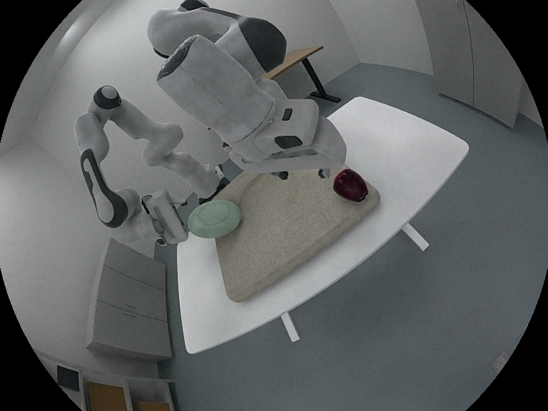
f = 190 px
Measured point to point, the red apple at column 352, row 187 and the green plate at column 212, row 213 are 42.3 centimetres apart.
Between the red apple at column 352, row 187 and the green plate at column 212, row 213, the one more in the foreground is the red apple.
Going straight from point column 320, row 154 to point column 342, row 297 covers 100.6 centimetres.
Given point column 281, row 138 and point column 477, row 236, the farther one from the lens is point column 477, row 236.
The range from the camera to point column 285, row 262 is 44.0 centimetres.
